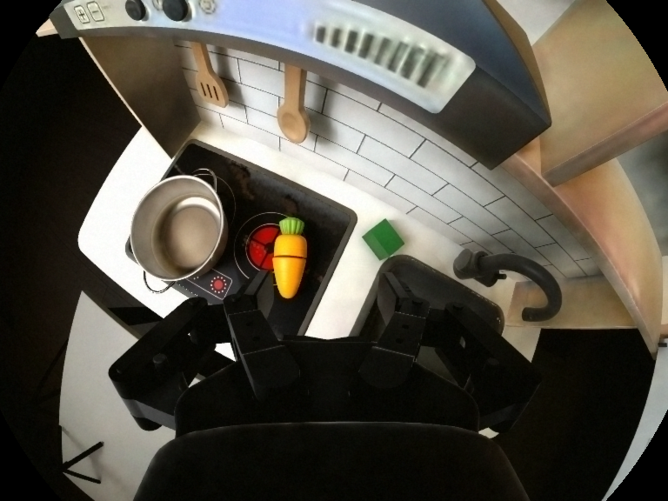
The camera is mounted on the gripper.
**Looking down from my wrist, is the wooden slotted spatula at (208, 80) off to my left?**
yes

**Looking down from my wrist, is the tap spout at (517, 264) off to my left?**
no

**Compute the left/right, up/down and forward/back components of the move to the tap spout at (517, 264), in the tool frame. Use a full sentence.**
In the gripper's own frame, the offset from the fingertips to the tap spout at (517, 264) is 21.4 centimetres right, 1.7 centimetres down and 7.4 centimetres forward.

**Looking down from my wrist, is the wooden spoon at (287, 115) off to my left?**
yes

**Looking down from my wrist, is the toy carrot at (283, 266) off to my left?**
yes

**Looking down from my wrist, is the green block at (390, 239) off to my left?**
no

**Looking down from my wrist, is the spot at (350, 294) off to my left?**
no

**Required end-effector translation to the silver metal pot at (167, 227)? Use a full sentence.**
Relative to the jaws and in their own frame, the silver metal pot at (167, 227) is 21.0 centimetres left, 1.3 centimetres up and 15.0 centimetres forward.

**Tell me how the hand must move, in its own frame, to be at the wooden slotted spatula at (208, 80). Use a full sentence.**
Measured from the fingertips in the tool frame, the wooden slotted spatula at (208, 80) lies 12.2 centimetres left, 17.6 centimetres up and 10.4 centimetres forward.

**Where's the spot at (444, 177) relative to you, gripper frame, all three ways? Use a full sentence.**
For the jaws to reach the spot at (444, 177), they need to travel 12.0 centimetres right, 6.9 centimetres up and 10.3 centimetres forward.

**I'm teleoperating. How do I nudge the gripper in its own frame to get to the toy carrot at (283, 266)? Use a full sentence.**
Measured from the fingertips in the gripper frame, the toy carrot at (283, 266) lies 4.5 centimetres left, 2.8 centimetres down and 11.5 centimetres forward.

